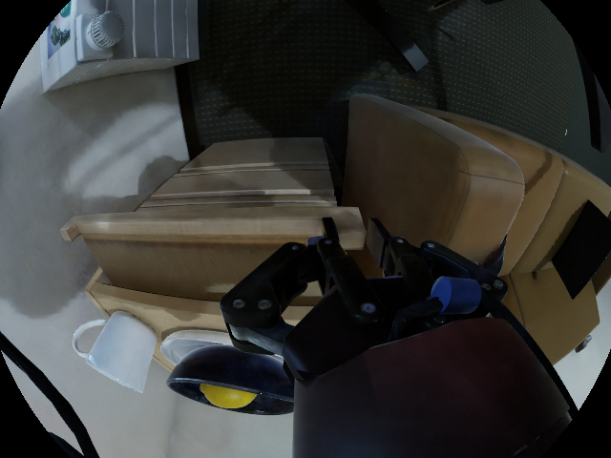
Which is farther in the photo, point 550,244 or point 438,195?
point 550,244

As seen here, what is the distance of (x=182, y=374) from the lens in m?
0.18

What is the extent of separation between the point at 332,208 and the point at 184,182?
0.39 metres

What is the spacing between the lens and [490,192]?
0.15 meters

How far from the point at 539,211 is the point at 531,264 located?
32.4 centimetres

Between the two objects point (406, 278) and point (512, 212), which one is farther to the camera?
point (512, 212)

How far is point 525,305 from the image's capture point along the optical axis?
0.53 metres

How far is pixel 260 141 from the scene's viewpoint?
2.236 feet

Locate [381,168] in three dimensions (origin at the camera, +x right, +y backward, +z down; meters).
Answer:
(0.136, -0.380, -0.109)

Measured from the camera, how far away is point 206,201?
1.211 feet

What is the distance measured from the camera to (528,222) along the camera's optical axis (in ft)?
1.46

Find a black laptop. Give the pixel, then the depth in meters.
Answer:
(557,260), 0.518 meters

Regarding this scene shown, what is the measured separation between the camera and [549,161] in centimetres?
33.8

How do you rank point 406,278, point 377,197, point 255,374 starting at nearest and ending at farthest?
1. point 406,278
2. point 255,374
3. point 377,197

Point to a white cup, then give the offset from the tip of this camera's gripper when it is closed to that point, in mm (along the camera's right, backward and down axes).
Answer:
(108, 354), offset (-275, -1, 154)

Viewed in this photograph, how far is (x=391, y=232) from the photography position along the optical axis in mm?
334

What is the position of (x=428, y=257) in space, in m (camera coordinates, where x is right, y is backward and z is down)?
(0.070, -0.115, 0.016)

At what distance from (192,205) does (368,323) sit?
37.2cm

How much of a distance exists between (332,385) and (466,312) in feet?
0.19
